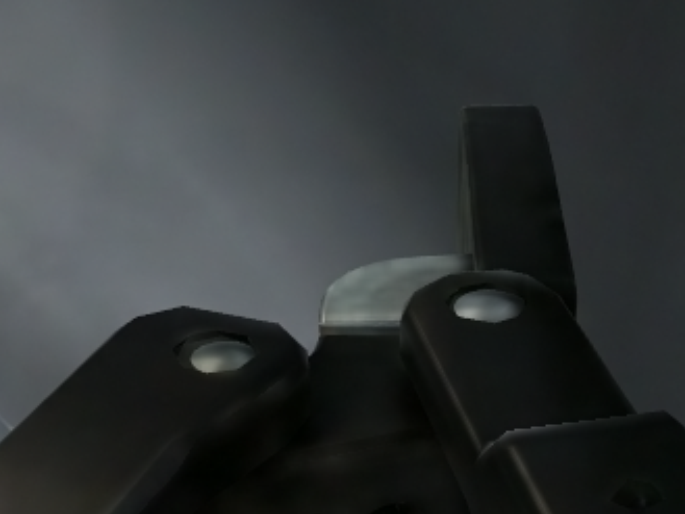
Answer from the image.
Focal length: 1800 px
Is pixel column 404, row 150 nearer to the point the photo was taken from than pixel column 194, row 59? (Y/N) N
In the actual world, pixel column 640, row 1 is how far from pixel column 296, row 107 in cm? 11.8
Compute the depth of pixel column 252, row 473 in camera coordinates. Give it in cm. 11.7
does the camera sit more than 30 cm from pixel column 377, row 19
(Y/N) N
